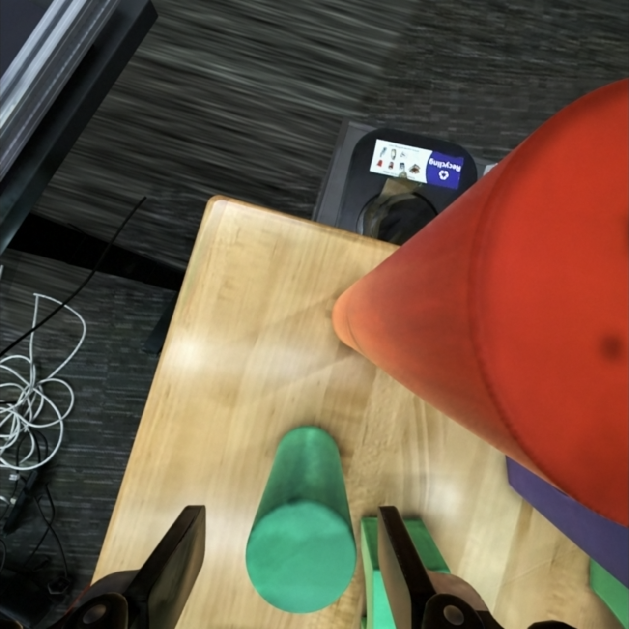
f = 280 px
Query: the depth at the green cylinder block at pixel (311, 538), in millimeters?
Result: roughly 97 mm
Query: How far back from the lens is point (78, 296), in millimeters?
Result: roughly 1135 mm
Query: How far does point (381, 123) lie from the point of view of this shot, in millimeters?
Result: roughly 1168 mm
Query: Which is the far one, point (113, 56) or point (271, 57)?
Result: point (271, 57)
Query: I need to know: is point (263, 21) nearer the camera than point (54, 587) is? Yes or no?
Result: no
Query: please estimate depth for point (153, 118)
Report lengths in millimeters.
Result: roughly 1164 mm
